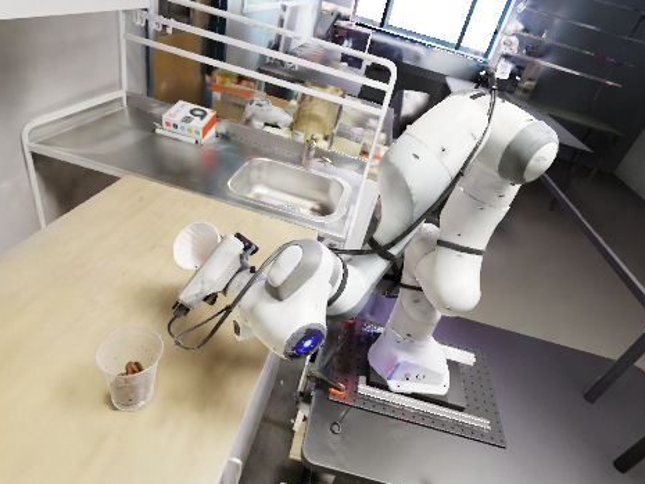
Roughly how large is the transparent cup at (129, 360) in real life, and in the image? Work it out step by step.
Real span ~ 14.0 cm
Edge pixels: (129, 327), (129, 410)
Span in pixels = 410 - 327 = 83 px
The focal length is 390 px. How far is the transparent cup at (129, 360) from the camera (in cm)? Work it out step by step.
Depth = focal length * real span / span in pixels = 390 * 14.0 / 83 = 65.8 cm
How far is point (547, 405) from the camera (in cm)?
112.2
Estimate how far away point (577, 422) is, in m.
1.099
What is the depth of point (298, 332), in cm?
55.9
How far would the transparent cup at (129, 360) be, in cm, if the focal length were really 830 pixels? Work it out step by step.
Depth = focal length * real span / span in pixels = 830 * 14.0 / 83 = 140.0 cm
